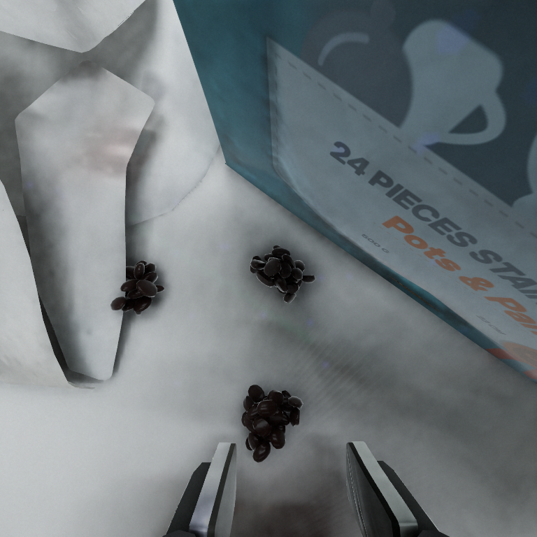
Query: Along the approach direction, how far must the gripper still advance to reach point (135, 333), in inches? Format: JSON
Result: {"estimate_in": 1.0}
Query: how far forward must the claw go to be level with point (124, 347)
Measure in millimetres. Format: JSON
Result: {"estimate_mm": 26}
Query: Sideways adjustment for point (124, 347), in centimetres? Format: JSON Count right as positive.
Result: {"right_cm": -8.6}
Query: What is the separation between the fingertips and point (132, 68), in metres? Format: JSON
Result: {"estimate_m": 0.219}
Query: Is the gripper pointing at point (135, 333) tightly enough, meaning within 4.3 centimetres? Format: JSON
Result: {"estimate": false}
